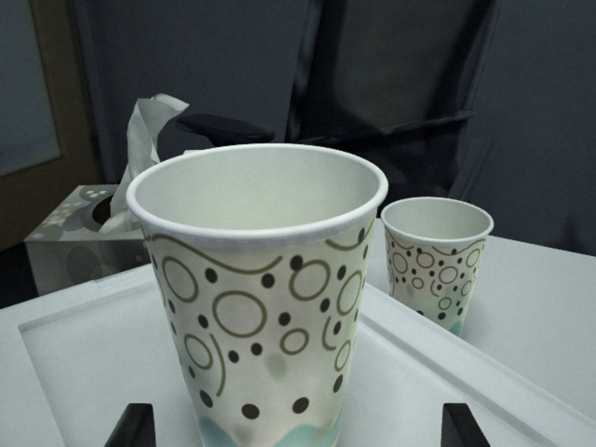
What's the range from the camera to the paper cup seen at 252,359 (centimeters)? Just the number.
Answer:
17.3
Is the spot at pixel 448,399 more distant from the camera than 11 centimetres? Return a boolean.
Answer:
True
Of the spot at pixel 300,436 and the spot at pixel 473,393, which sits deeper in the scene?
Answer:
spot at pixel 473,393
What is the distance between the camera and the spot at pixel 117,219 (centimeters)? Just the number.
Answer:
43.8
